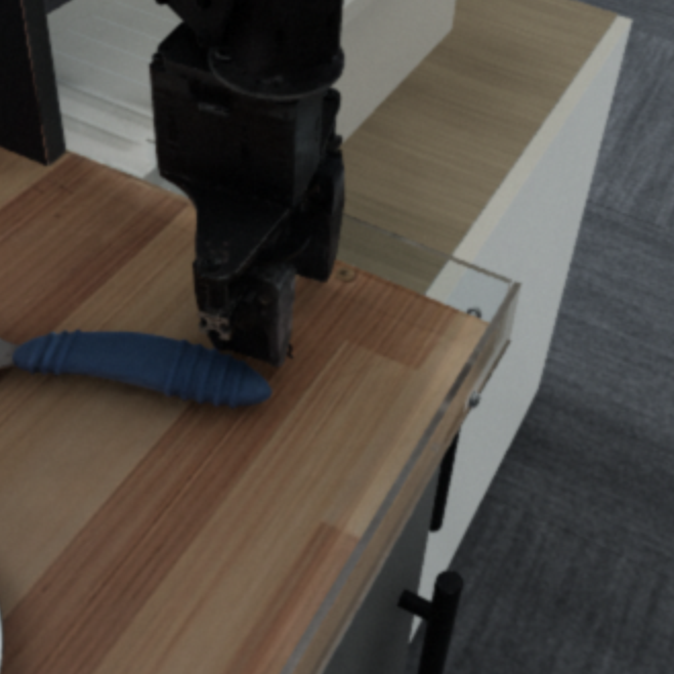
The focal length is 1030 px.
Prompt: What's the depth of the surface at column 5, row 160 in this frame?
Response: 0.436 meters.

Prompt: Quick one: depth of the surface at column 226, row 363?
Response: 0.350 meters.

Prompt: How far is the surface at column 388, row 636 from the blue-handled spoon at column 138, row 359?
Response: 0.213 meters.

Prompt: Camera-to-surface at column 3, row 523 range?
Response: 0.324 meters.

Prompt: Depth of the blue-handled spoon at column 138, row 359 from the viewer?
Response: 0.344 meters.

